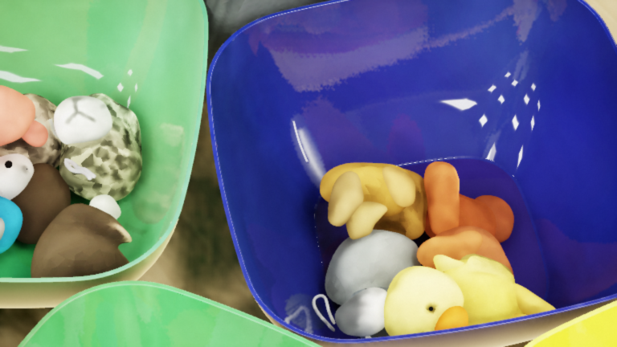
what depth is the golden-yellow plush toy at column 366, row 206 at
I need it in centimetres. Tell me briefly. Somewhere near 93.9cm.
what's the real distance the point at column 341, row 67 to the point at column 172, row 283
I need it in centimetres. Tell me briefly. The distance is about 13.4cm.
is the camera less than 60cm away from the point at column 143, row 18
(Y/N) N
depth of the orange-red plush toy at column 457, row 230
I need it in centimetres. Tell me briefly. About 94.3cm from the camera.
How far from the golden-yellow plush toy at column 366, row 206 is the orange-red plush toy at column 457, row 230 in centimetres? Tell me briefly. Looks like 4.4cm.
